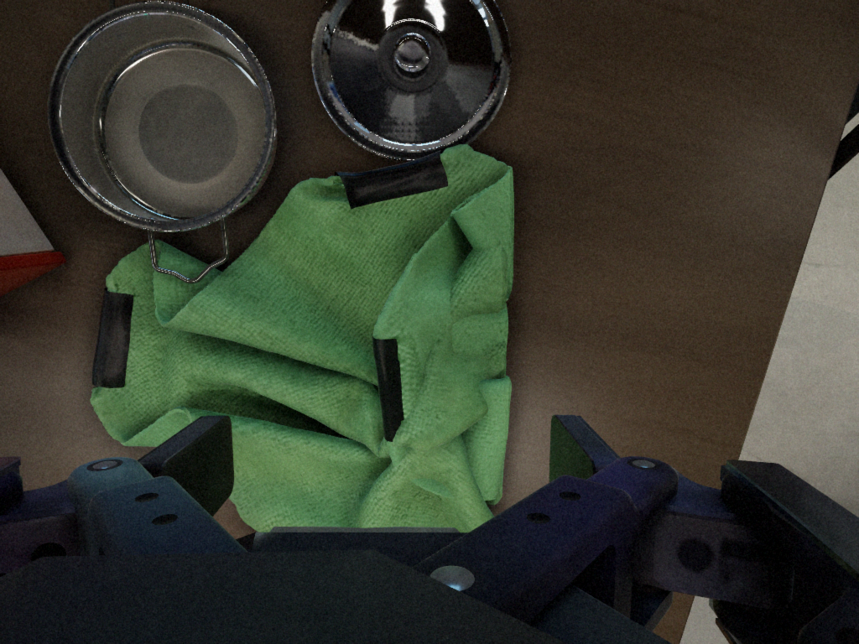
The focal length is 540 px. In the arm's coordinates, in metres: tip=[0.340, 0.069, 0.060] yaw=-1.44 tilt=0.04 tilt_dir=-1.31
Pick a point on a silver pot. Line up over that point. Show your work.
Silver pot: pixel (116, 116)
Spot straight below the gripper: (399, 378)
Gap right in the picture ≈ -0.139 m
Gap up in the picture ≈ 0.122 m
Picture right, in the arm's axes = (cos(yaw), sin(yaw)) = (cos(-1.44), sin(-1.44)) = (0.130, -0.991)
Picture up, in the arm's axes = (-sin(yaw), cos(yaw)) = (0.991, 0.130)
Move = gap right * picture right + gap up * picture up = -0.139 * (0.130, -0.991) + 0.122 * (0.991, 0.130) = (0.103, 0.154) m
New position = tip + move = (0.340, 0.069) + (0.103, 0.154) = (0.443, 0.223) m
Length of the move = sqrt(0.103^2 + 0.154^2) = 0.185 m
Lined up before moving (within 0.02 m)? 0.185 >= 0.02, so no
